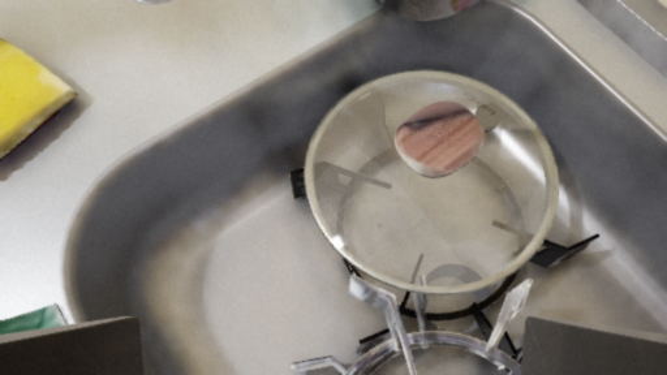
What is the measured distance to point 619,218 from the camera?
42.1 centimetres

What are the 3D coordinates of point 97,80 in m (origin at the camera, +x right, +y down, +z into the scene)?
(-0.165, -0.075, 0.374)

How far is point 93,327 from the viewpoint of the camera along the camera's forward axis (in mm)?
84

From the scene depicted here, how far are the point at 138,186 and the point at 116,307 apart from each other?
0.084 meters

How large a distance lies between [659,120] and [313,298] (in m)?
0.275

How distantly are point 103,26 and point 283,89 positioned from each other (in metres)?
0.140

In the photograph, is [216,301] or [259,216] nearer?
[216,301]

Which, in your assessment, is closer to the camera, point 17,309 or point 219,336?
point 17,309

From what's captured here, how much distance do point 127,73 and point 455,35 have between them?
0.847 feet

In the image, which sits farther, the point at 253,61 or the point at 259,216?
the point at 259,216

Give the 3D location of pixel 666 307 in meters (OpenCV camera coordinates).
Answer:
(0.253, 0.091, 0.408)

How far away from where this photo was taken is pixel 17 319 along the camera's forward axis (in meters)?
0.302

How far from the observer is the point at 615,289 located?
16.49 inches

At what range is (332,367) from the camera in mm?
397

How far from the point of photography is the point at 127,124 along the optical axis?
0.359m

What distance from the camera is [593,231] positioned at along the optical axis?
433 millimetres

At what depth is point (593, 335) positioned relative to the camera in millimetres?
78
